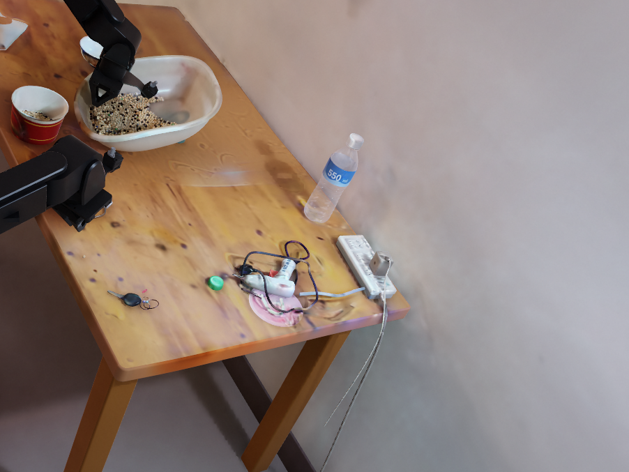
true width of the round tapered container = 0.11 meters
